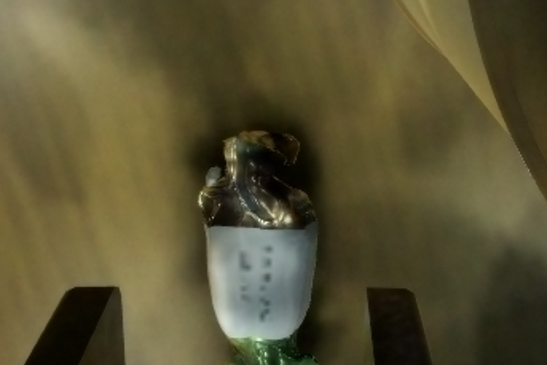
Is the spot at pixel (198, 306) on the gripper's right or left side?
Left

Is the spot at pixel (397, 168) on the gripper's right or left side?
Right

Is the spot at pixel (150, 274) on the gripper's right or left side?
Left

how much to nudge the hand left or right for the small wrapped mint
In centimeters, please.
Right 0.5cm

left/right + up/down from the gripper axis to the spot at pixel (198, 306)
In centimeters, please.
Left 1.1cm, down 1.3cm

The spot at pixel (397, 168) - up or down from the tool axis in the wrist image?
Up

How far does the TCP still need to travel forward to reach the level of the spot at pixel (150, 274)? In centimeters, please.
3.7cm

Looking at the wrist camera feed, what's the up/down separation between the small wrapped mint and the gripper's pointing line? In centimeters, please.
Up 0.7cm

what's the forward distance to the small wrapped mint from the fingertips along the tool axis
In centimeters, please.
2.5cm

